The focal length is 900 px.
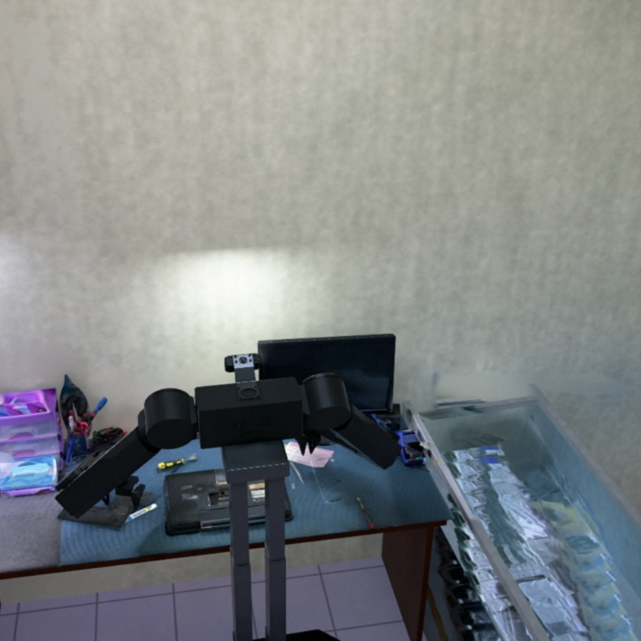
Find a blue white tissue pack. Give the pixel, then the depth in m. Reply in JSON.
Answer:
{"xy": [17, 476], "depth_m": 2.825}

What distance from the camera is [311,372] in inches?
119.75

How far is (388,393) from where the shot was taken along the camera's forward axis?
3.113m

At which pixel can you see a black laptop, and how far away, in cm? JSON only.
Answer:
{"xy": [184, 496], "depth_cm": 280.5}

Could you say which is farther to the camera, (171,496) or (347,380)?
(347,380)

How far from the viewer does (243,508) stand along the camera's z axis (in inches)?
89.13

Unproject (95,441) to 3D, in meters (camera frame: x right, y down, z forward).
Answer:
(-0.751, 0.406, 3.024)

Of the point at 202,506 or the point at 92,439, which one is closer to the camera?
the point at 202,506

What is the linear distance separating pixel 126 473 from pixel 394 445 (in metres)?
0.764

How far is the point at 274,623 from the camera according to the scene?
2.486 metres

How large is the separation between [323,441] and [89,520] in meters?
0.816

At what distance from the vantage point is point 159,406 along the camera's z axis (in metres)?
2.224

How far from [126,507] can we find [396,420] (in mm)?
962

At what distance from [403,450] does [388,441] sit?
1.558 ft

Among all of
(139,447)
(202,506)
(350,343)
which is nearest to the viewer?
(139,447)

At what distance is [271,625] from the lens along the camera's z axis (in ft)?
8.155

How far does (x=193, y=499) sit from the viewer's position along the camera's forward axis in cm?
279.2

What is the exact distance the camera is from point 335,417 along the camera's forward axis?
2.319 meters

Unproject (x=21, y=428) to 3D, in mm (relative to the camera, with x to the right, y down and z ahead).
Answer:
(-942, 342, 2853)
